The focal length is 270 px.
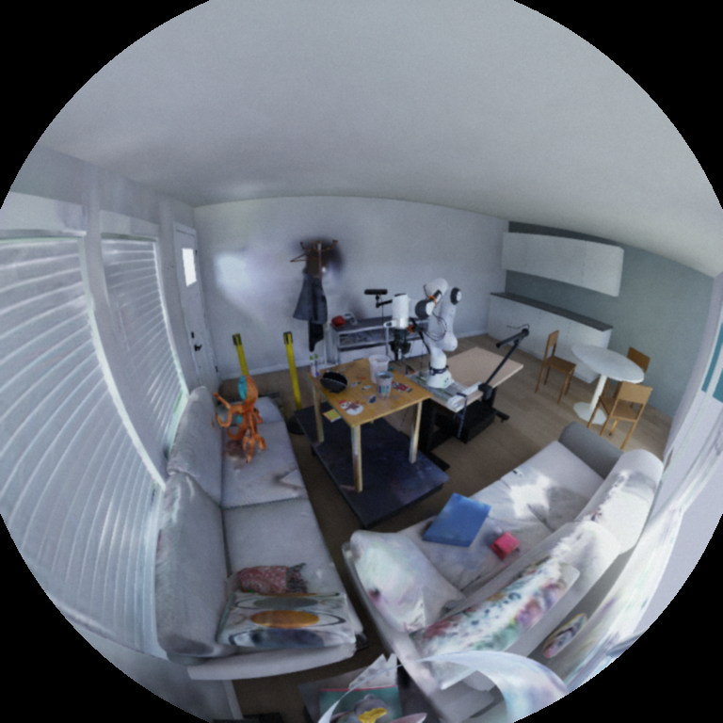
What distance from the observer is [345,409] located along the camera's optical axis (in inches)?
51.62

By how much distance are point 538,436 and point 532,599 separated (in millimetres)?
2177

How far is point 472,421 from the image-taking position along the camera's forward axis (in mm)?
2255

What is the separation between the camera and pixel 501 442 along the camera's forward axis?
2.29m

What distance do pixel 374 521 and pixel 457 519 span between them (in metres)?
0.45

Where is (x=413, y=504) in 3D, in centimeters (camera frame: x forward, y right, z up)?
(145.8, 31.6, -86.3)

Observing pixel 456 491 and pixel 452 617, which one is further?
pixel 456 491

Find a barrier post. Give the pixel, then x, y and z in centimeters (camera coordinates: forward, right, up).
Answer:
(291, 362), at (240.1, -63.8, -1.3)

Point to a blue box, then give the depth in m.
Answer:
(454, 520), 1.180 m

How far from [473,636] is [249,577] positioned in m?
0.94

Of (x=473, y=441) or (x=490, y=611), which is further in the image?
(x=473, y=441)

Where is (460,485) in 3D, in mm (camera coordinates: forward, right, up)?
(1890, 787, -981)

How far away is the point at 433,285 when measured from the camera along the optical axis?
4.940 feet

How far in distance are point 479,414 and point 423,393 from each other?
123.5 cm

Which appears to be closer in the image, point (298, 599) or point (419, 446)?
point (298, 599)

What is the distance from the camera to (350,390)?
147.7 centimetres

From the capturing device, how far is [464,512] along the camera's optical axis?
1.21 metres

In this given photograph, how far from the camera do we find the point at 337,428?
1998 mm

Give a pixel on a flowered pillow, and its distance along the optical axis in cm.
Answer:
(497, 631), 44.0 cm

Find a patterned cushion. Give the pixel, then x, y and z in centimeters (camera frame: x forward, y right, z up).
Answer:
(308, 618), at (62.2, -18.5, -89.5)

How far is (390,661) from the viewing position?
1.673 ft
